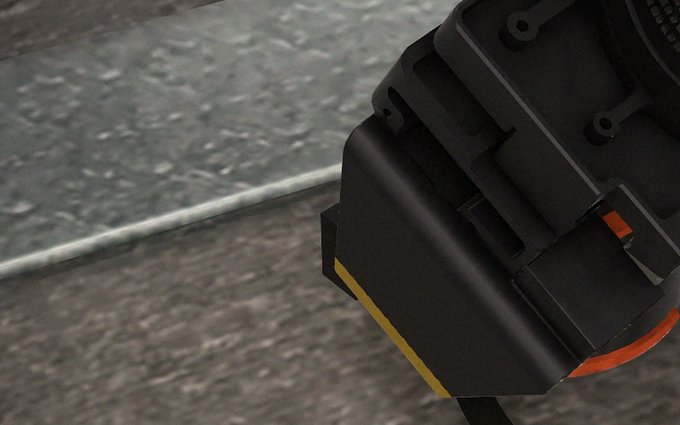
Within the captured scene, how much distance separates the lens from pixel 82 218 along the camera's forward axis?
561 millimetres

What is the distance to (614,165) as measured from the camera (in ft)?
1.44

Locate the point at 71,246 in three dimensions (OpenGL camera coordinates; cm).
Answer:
(-6.0, -0.8, -55.5)

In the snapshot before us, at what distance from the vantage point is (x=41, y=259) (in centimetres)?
55.4

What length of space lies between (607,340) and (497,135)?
4.2cm

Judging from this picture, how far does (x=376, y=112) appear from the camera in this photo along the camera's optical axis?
46.1 cm

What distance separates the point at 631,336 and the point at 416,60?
10.3 cm

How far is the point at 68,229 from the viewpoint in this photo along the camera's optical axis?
1.832ft

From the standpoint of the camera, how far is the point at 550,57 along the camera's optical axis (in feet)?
1.46

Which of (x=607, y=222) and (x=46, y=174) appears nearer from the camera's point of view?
(x=607, y=222)

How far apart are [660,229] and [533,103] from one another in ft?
0.10

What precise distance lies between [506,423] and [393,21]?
137 millimetres

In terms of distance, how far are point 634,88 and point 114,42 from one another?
0.645 ft

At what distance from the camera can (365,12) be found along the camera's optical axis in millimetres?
614

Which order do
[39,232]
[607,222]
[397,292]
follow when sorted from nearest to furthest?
[397,292] → [607,222] → [39,232]

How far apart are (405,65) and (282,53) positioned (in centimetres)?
15.8

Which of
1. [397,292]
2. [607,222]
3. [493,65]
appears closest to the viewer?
[493,65]

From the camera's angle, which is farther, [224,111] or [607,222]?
[224,111]

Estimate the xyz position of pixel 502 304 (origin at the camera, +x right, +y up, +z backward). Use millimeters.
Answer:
(30, -17, -458)

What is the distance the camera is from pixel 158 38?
0.61 meters

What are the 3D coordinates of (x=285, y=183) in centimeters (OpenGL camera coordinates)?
(-1.2, 0.7, -57.0)

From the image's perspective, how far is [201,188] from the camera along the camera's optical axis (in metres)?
0.57

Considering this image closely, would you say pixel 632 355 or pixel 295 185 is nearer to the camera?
pixel 632 355
